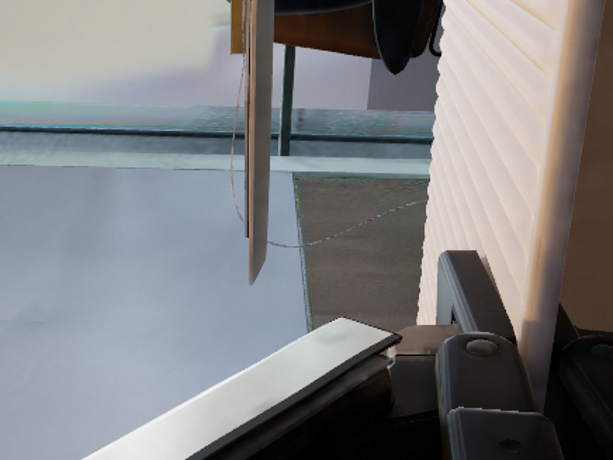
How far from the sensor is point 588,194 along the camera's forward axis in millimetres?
281

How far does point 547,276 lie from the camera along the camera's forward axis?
0.118 m

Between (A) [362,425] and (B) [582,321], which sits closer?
(A) [362,425]

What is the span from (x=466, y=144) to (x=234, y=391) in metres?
0.106

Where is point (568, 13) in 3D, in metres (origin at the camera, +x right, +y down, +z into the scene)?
(0.031, -0.026, 0.107)

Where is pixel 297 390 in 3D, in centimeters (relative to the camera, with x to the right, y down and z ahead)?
(-0.1, 1.9, 10.7)

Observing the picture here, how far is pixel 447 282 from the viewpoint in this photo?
155 millimetres

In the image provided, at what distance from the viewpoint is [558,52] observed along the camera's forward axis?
111mm

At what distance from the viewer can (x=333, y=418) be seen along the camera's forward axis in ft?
0.365

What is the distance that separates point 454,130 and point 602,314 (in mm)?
118

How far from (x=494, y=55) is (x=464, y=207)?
0.043 metres

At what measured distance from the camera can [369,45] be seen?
1.951 m

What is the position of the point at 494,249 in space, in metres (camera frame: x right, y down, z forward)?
(0.032, 0.003, 0.154)

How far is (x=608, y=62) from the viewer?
26.7 cm

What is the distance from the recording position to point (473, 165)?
18.1 cm

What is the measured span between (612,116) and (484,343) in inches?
6.70

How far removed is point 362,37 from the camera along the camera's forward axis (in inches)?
77.09

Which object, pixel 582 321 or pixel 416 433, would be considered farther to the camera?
pixel 582 321

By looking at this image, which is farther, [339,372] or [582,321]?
[582,321]

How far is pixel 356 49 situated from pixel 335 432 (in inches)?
74.83
